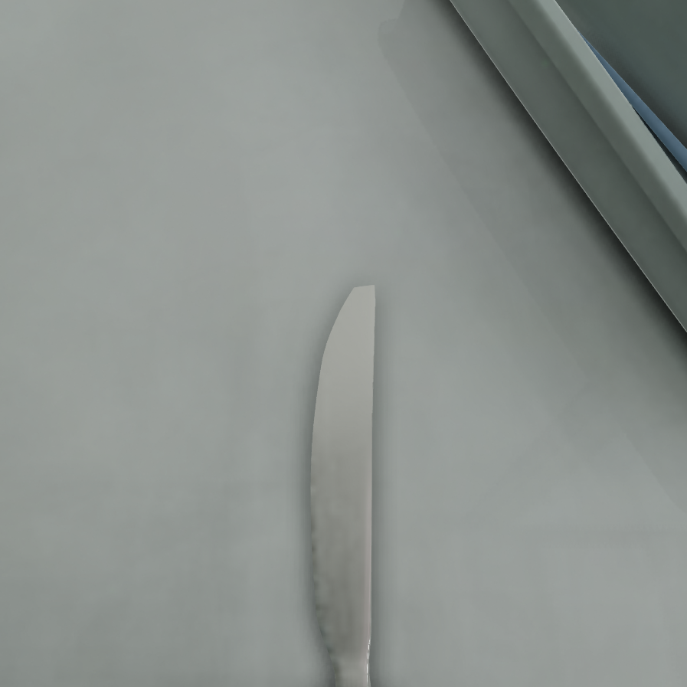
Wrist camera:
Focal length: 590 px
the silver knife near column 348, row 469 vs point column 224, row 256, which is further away point column 224, row 256
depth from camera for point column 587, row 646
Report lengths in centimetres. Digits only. 16.9
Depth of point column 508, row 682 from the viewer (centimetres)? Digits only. 16.3
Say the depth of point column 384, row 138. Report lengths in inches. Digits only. 10.8
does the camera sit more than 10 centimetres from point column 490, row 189 yes
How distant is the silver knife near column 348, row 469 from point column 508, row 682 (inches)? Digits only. 2.9
